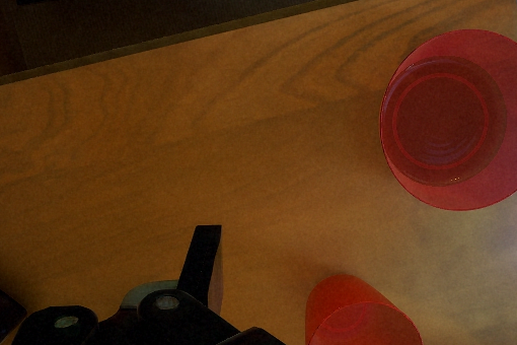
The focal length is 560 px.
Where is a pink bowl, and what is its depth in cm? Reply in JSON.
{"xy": [493, 129], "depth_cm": 42.2}
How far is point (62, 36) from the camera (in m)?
1.115
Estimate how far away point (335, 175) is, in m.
0.421
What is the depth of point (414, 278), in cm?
43.8
